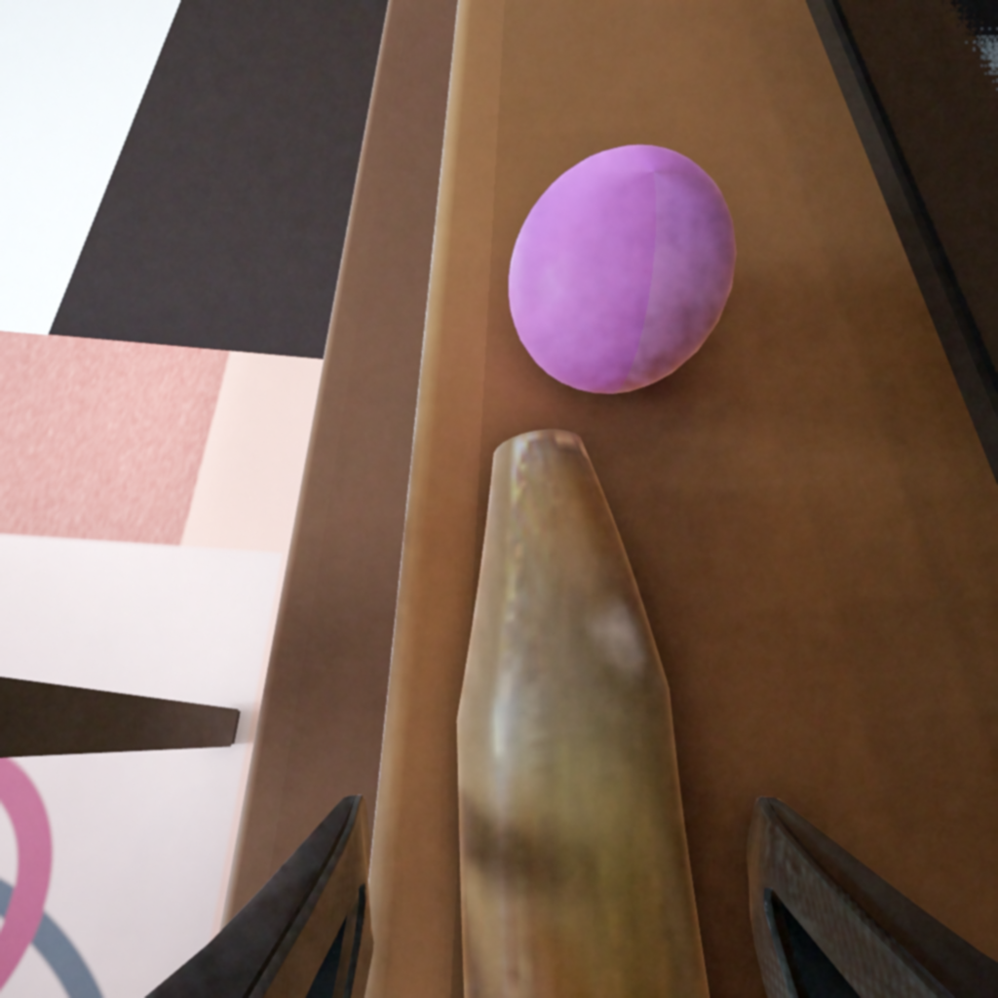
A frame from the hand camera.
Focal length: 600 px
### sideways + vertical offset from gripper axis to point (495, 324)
0.4 inches to the left / 2.9 inches up

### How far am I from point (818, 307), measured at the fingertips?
roughly 5.9 inches

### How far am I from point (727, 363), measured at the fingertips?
roughly 4.6 inches

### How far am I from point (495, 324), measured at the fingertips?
roughly 4.5 inches

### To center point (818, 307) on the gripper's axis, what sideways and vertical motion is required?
3.1 inches to the right / 3.1 inches up

